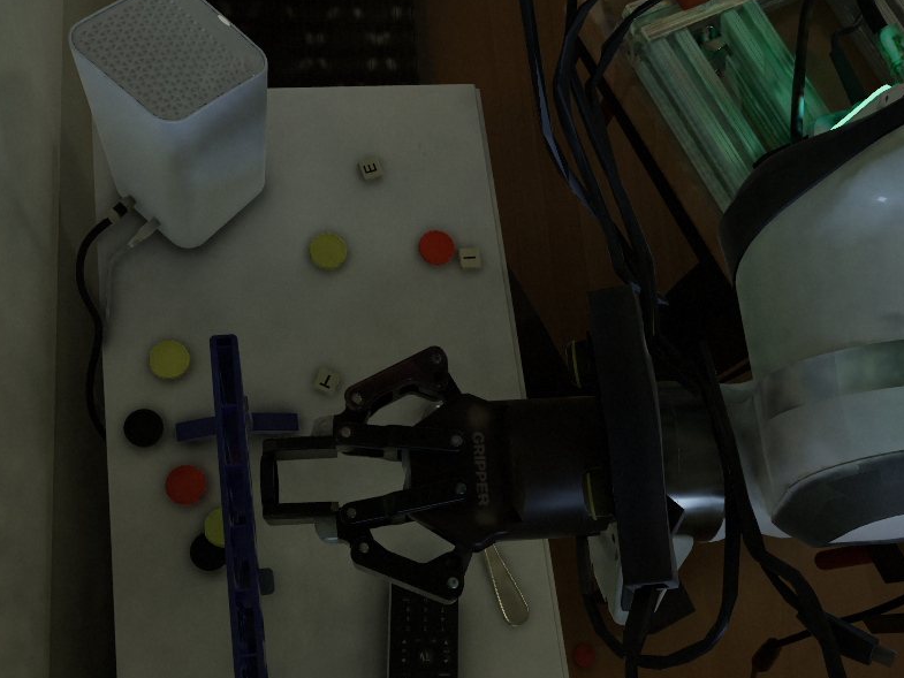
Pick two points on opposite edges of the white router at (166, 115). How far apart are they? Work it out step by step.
Physical size ≈ 13.1 cm
Opposite edges: (98, 129), (266, 96)
Size in pixels = sqrt((266 - 98)^2 + (129 - 96)^2) = 171 px
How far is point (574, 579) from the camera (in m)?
1.42
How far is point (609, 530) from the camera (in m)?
0.51
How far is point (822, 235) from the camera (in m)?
0.40
